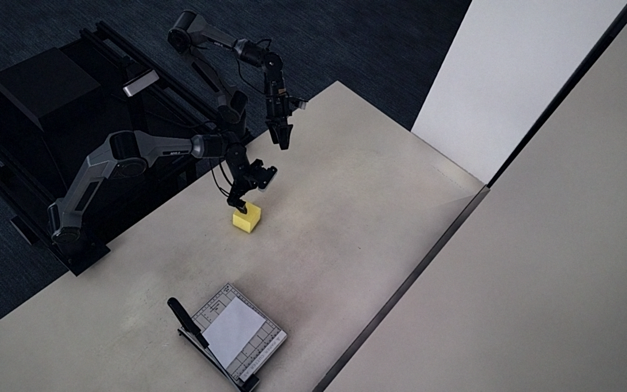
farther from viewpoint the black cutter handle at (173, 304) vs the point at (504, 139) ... the point at (504, 139)
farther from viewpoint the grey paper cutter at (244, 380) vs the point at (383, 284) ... the point at (383, 284)
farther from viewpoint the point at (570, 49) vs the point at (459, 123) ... the point at (459, 123)
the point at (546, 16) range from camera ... 1.25 meters
